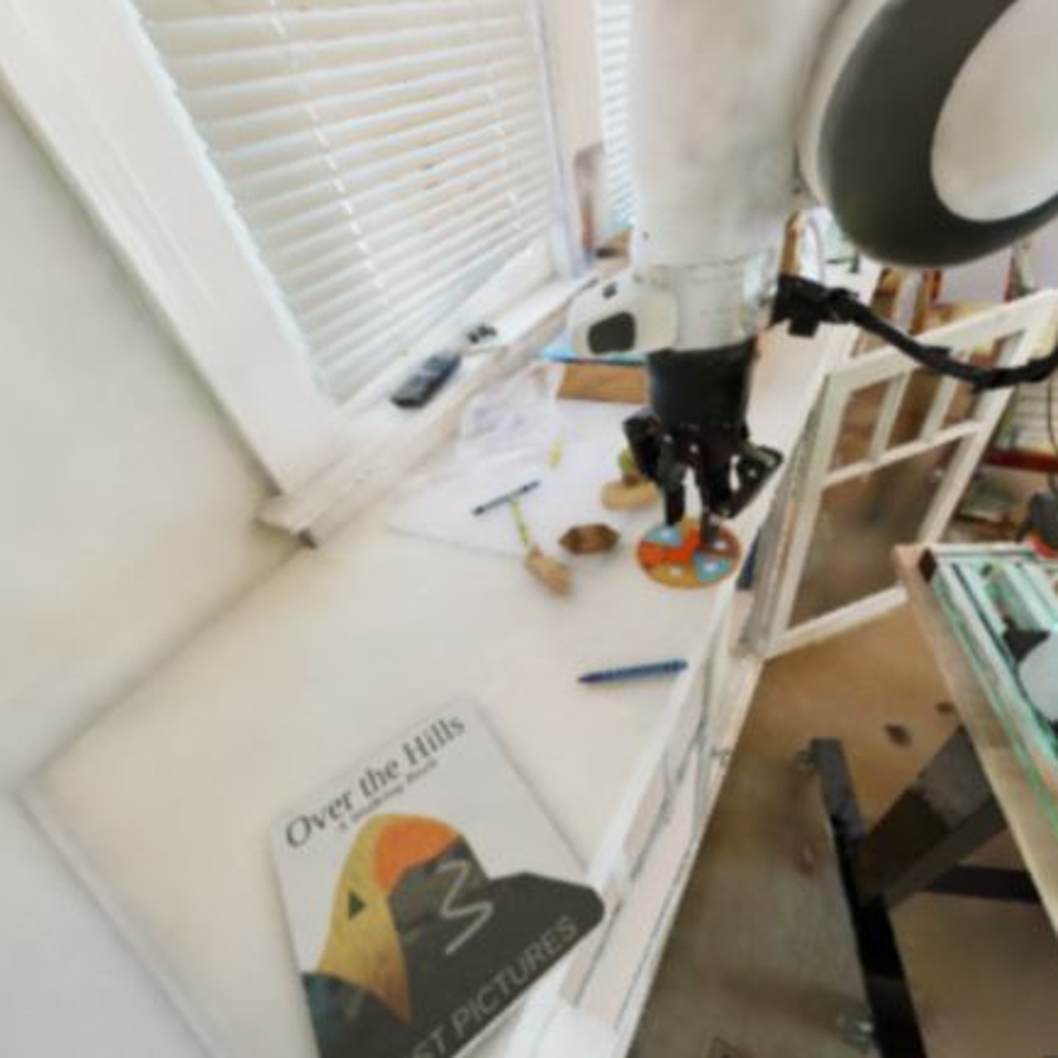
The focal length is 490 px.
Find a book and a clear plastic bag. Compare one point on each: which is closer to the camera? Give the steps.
Book: at (452, 937), depth ≈ 27.9 cm
Clear plastic bag: at (505, 413), depth ≈ 63.3 cm
Depths: 27.9 < 63.3
Closer to the camera: book
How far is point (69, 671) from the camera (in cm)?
43.6
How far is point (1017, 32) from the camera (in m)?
0.147
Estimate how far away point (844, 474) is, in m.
1.046
